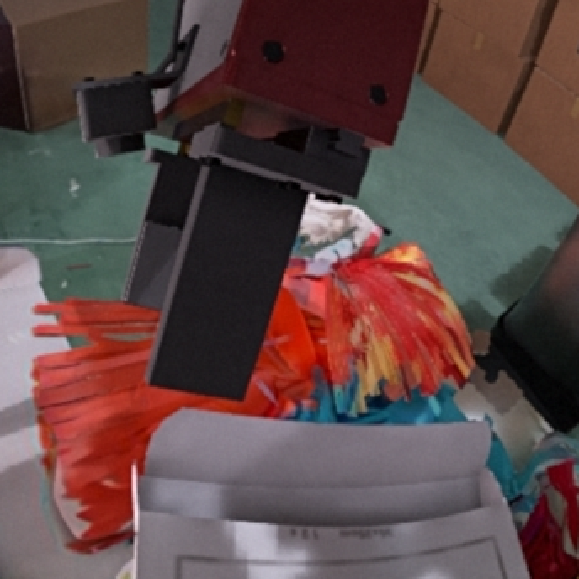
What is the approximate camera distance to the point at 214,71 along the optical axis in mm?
111

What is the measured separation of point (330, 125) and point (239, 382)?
7.4 centimetres

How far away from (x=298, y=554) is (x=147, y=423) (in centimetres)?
25.5

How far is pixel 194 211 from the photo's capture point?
130 mm

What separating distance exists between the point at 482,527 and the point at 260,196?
6.28 inches

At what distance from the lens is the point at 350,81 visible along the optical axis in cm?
11.0

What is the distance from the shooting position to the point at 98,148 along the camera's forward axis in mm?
158

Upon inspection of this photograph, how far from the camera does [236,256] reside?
0.135 meters

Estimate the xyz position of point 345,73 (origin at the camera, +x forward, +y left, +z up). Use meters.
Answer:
(0.109, -0.013, 0.048)

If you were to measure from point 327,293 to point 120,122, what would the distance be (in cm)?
31.9

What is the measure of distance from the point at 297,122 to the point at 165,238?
110 millimetres

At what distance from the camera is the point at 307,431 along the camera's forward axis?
18.4 cm

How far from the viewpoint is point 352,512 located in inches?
7.61

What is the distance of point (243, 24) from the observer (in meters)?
0.098

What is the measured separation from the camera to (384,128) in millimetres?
116

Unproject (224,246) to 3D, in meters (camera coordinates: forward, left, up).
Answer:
(0.133, 0.017, 0.011)

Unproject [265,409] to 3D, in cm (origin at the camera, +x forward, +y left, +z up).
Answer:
(40.8, 1.8, -9.5)

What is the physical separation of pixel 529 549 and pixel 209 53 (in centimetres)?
42.7
